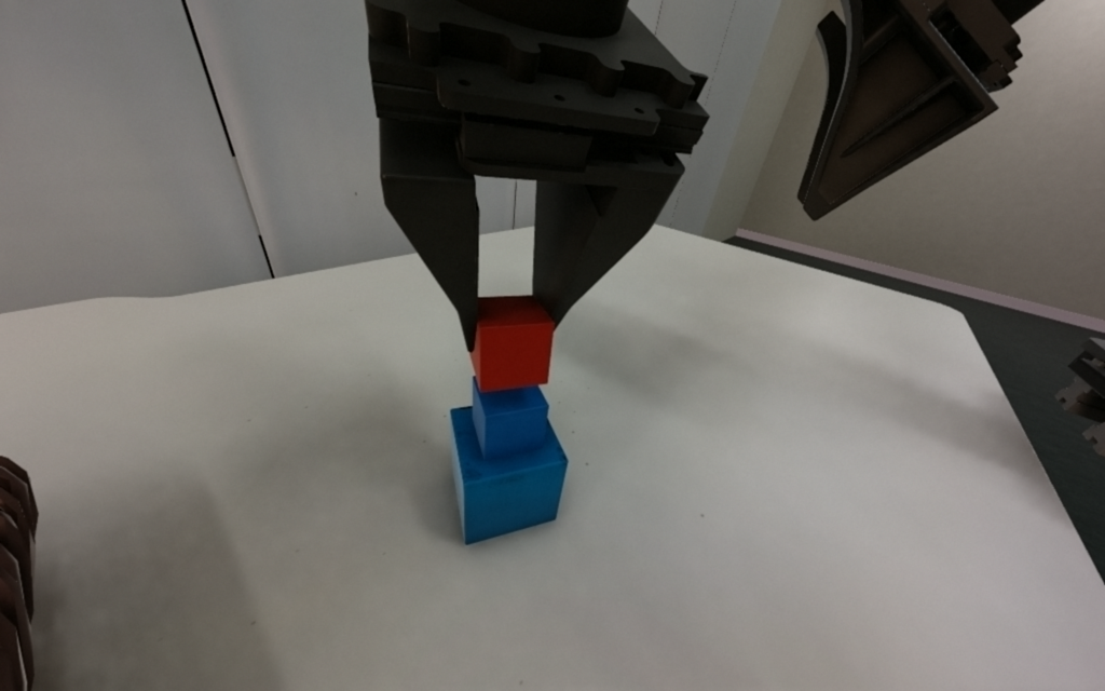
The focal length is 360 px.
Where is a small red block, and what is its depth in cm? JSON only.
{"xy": [519, 330], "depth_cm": 13.2}
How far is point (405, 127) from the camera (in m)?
0.088
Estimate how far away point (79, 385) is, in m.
0.239
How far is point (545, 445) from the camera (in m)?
0.178
